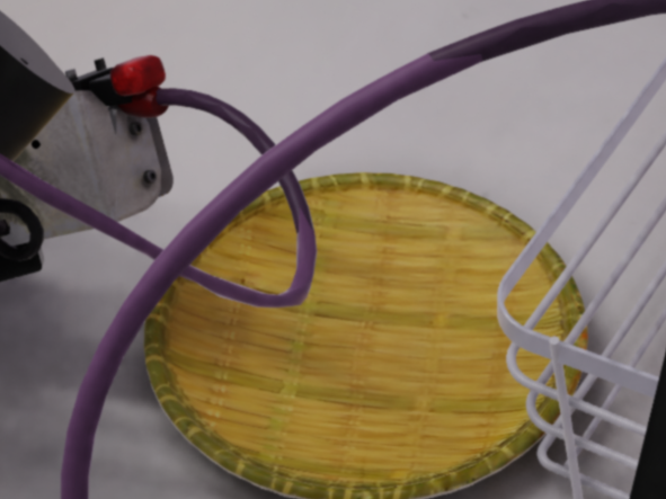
Tell me if the white wire dish rack at (x=529, y=337) is beyond 200 cm from the camera.
[A] No
[B] Yes
[A] No
When you look at this picture and think about how far things are from the camera, which would you say is nearer, the surface at (x=218, y=17) or the surface at (x=150, y=371)?
[A] the surface at (x=150, y=371)
[B] the surface at (x=218, y=17)
[A] the surface at (x=150, y=371)
I need the actual distance from the surface at (x=543, y=85) to the white wire dish rack at (x=529, y=337), not the on-screen one.
[A] 28 cm
[B] 60 cm
[A] 28 cm
What's the z-distance of the surface at (x=543, y=85) from the camera?
[A] 88 cm
[B] 130 cm
[B] 130 cm
In this picture, how far from the camera is the surface at (x=34, y=305)?
[A] 212 cm
[B] 371 cm
[C] 650 cm
[D] 121 cm
[D] 121 cm
Does the surface at (x=123, y=457) lie beyond 200 cm of the camera?
[A] No
[B] Yes
[A] No
